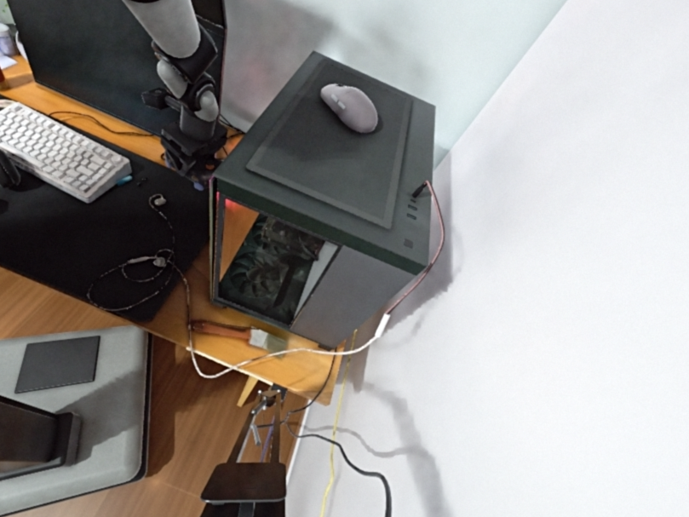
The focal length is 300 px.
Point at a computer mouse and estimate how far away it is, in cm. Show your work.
Position in the image: (343, 105)
Edges: (339, 117), (363, 93)
Size in pixels = √((363 - 339)² + (117 - 93)²) = 34 px
Real size ≈ 5.5 cm
Depth = focal length × real size / size in pixels = 300 × 5.5 / 34 = 48.5 cm
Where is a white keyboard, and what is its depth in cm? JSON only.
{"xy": [50, 142], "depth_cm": 71.8}
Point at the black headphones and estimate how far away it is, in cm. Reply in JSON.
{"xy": [4, 167], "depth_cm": 62.3}
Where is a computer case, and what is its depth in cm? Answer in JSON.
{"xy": [338, 252], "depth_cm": 40.2}
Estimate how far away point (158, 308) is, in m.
0.612
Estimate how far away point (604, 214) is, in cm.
33.8
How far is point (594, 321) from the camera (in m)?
0.299
